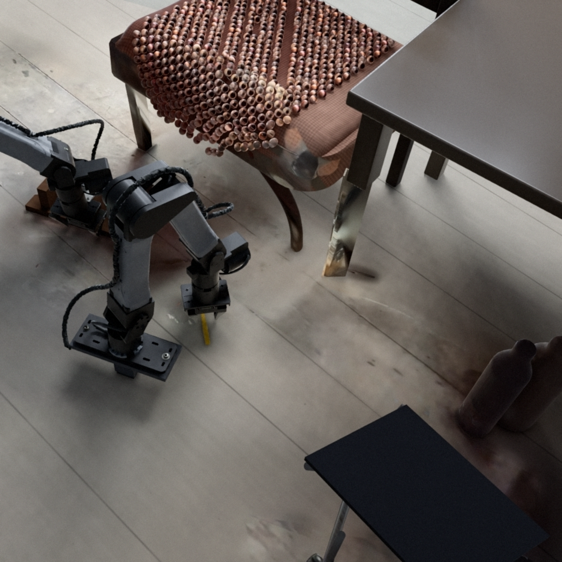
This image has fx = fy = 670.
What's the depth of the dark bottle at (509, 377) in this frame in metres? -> It's about 1.25 m away.
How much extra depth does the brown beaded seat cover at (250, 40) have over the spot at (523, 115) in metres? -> The brown beaded seat cover at (250, 40) is farther by 0.34 m.
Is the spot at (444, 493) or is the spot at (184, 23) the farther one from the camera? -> Looks like the spot at (184, 23).
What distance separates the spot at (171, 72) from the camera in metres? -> Somewhere near 1.47 m.
